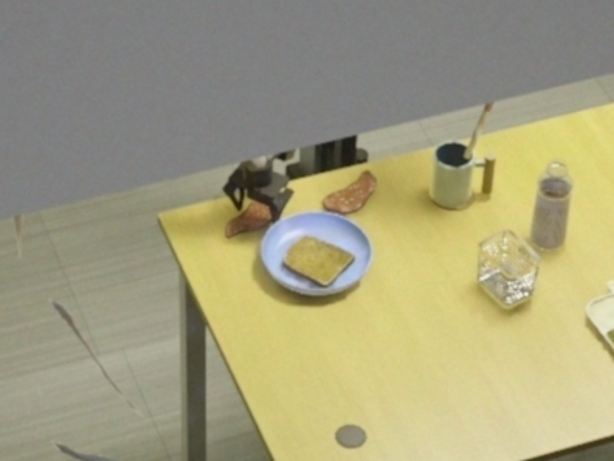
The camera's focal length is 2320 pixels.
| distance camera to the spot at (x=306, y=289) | 4.30 m. |
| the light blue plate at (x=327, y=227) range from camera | 4.45 m. |
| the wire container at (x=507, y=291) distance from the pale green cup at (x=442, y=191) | 0.30 m. |
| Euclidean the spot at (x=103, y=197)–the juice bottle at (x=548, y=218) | 1.51 m. |
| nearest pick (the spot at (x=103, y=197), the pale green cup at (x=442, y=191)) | The pale green cup at (x=442, y=191). |
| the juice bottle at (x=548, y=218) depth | 4.38 m. |
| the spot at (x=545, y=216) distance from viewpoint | 4.38 m. |
